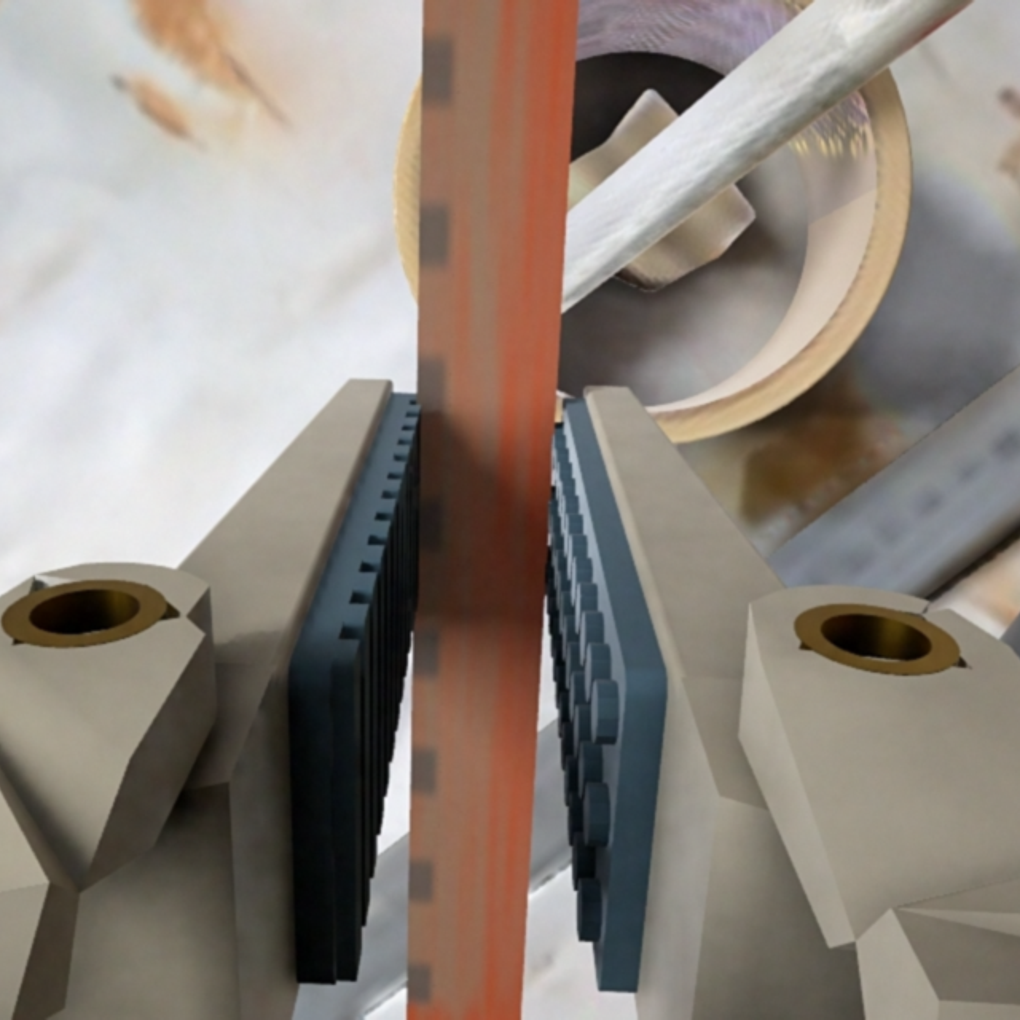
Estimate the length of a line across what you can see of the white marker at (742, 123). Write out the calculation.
True span ≈ 1.5 cm
Edges: (714, 86), (768, 156)
Span in pixels = √((768 − 714)² + (156 − 86)²) = 88 px
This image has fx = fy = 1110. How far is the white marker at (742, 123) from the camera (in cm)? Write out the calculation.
Depth = focal length × true span ÷ span in pixels = 1110 × 1.5 ÷ 88 = 18.9 cm
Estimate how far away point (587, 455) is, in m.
0.085
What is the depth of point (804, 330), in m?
0.204
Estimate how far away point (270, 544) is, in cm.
6.3
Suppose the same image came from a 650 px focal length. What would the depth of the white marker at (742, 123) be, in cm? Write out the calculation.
Depth = focal length × true span ÷ span in pixels = 650 × 1.5 ÷ 88 = 11.1 cm
